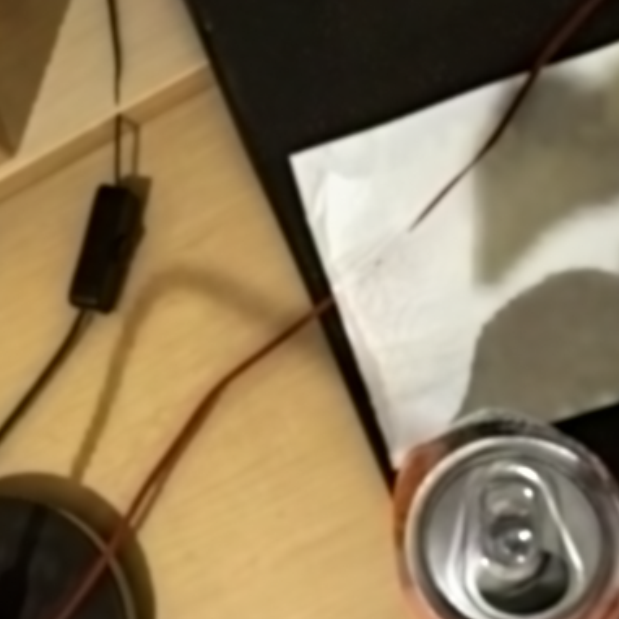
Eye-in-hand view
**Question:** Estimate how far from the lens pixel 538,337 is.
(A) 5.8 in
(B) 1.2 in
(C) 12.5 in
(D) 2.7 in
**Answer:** (C)

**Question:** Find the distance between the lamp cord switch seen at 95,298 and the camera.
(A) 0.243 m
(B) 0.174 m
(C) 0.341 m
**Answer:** (C)

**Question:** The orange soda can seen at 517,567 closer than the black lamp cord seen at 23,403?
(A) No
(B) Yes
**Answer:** (B)

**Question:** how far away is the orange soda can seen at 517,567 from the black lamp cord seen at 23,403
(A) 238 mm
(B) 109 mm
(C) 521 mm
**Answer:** (A)

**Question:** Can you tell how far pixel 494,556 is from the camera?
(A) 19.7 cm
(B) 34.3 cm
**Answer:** (A)

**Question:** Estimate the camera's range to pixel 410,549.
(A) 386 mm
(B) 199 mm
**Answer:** (B)

